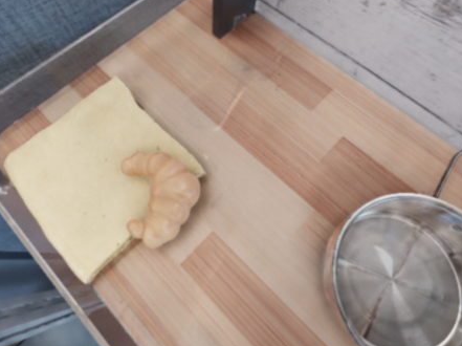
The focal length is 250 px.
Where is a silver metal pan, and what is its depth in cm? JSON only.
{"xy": [457, 282], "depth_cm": 15.7}
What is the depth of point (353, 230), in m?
0.17
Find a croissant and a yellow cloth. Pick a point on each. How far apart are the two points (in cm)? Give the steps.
Croissant: pixel (170, 173), depth ≈ 15.7 cm
Yellow cloth: pixel (95, 210), depth ≈ 16.8 cm
Difference in the image plane ≈ 5.7 cm
Depth difference = 16.8 - 15.7 = 1.1 cm
Distance = sqrt(difference in the image plane^2 + depth difference^2) = sqrt(5.7^2 + 1.1^2) = 5.8 cm
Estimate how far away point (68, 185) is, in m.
0.17
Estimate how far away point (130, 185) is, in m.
0.17
